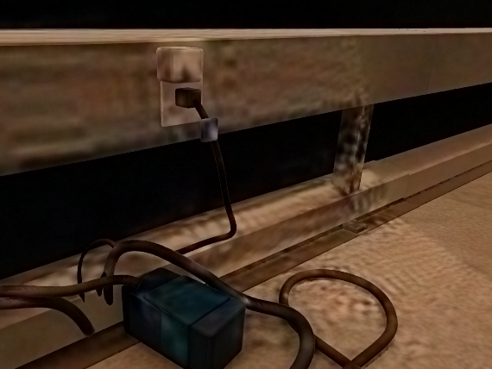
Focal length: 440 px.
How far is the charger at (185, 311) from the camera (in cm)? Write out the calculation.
Physical size ≈ 10.4 cm
Endpoints: (159, 353), (203, 283)
Apparent size = √((203 − 159)² + (353 − 283)²) = 83 px
Depth = focal length × physical size ÷ apparent size = 440 × 10.4 ÷ 83 = 55.1 cm
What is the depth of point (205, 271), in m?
0.583
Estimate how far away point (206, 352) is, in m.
0.494
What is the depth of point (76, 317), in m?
0.541
